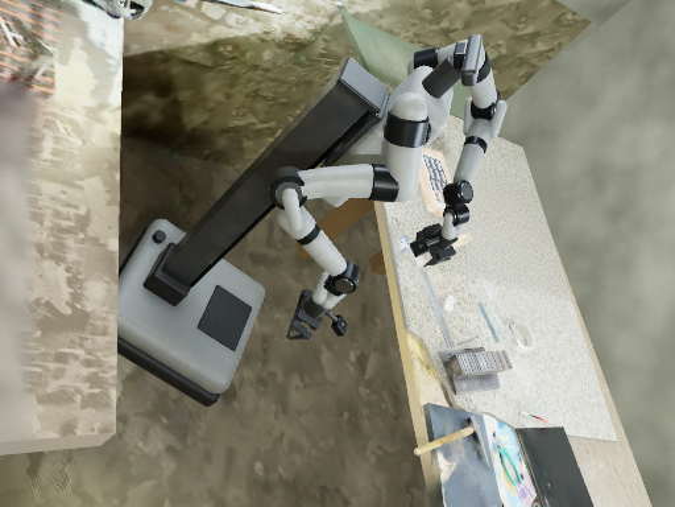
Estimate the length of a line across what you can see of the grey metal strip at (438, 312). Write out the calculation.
True size: about 23.5 cm
Edge pixels: (423, 270), (451, 347)
Size in pixels = sqrt((451 - 423)^2 + (347 - 270)^2) = 82 px
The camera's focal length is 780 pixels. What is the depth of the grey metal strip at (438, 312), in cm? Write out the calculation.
Distance from the camera = focal length * true size / size in pixels = 780 * 23.5 / 82 = 223.5 cm
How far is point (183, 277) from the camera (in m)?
2.433
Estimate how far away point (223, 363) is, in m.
2.504
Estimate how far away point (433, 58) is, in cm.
193.3
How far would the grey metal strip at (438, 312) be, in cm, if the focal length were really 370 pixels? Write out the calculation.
Distance from the camera = focal length * true size / size in pixels = 370 * 23.5 / 82 = 106.0 cm
